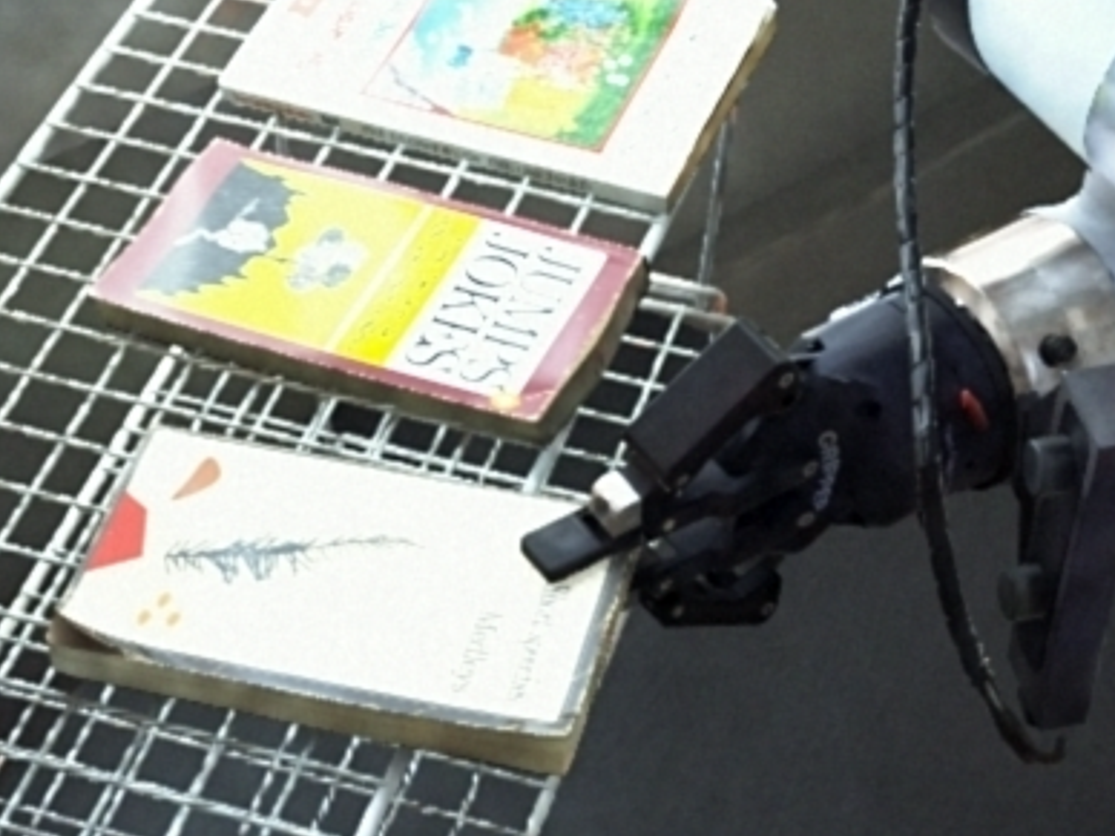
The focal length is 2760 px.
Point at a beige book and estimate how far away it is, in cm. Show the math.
Position in the image: (283, 610)
Edge pixels: (92, 540), (608, 648)
Size in the image = √((608 − 92)² + (648 − 540)²) = 527 px
True size ≈ 17.9 cm
Depth = focal length × true size ÷ size in the image = 2760 × 17.9 ÷ 527 = 93.7 cm
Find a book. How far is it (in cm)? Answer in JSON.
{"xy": [527, 70], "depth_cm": 111.5}
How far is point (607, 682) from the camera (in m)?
1.418
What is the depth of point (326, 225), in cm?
104.2
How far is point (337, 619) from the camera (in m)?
0.907
